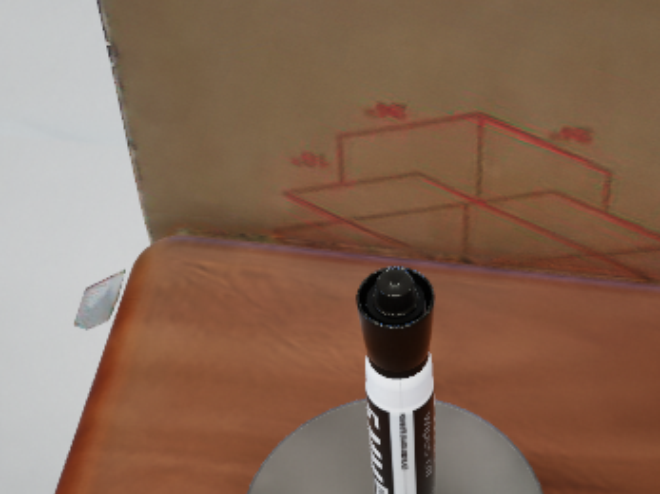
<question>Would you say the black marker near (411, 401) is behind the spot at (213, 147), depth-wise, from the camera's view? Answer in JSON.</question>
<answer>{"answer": false}</answer>
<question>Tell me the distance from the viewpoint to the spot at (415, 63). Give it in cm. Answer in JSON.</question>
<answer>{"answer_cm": 55.3}</answer>
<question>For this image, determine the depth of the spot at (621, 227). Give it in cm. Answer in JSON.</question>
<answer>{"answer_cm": 59.5}</answer>
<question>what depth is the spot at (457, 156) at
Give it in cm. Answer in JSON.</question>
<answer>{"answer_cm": 58.3}</answer>
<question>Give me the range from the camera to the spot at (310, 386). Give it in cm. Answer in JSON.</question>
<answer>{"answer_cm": 57.7}</answer>
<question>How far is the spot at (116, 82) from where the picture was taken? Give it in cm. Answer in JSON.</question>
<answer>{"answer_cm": 58.8}</answer>
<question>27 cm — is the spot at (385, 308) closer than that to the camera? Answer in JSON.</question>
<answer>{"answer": false}</answer>
